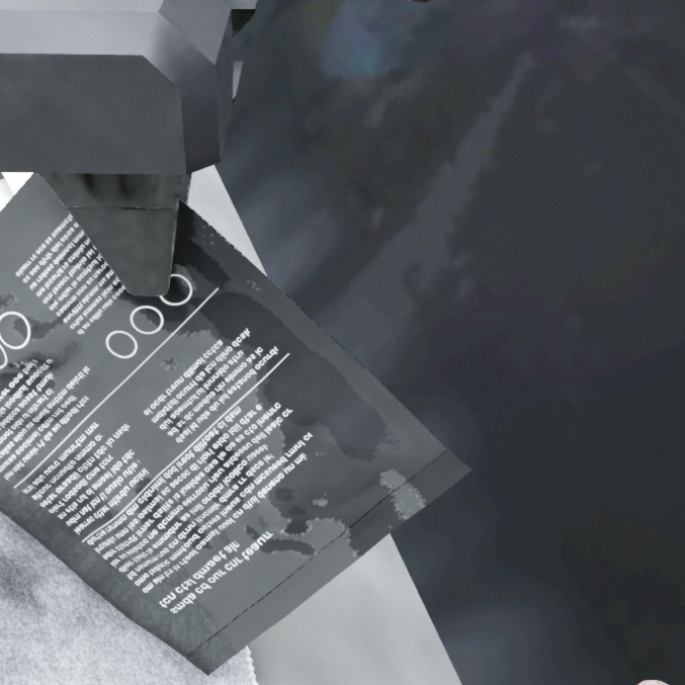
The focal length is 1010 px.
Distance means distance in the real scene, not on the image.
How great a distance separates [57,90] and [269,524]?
0.19 m

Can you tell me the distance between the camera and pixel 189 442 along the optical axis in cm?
32.1

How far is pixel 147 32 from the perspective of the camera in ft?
0.56

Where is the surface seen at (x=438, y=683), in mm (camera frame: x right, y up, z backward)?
(47, -167, -494)

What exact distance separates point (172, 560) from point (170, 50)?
0.679ft

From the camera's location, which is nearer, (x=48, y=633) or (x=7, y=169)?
(x=7, y=169)

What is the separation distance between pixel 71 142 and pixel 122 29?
0.02 m

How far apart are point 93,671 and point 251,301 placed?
0.437ft

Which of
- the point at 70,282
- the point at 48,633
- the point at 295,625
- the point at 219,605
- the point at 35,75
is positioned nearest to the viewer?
the point at 35,75

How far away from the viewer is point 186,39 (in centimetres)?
17.4

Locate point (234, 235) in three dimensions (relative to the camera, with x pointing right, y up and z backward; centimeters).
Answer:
(-7.3, 7.2, -68.3)

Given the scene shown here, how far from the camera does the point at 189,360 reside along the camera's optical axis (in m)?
0.31

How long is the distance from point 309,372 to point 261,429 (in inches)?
0.94

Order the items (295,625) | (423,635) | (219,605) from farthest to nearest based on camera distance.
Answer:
(423,635)
(295,625)
(219,605)

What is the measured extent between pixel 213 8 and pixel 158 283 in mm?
103

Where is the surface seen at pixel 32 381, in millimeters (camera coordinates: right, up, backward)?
(-97, -12, -317)

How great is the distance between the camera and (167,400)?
31.7 cm

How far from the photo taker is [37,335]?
306 mm

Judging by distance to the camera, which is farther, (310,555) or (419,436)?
(310,555)

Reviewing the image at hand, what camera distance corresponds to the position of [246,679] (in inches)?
15.02

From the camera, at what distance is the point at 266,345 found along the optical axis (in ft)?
1.01

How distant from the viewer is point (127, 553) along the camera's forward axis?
0.34m

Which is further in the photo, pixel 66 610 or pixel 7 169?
pixel 66 610
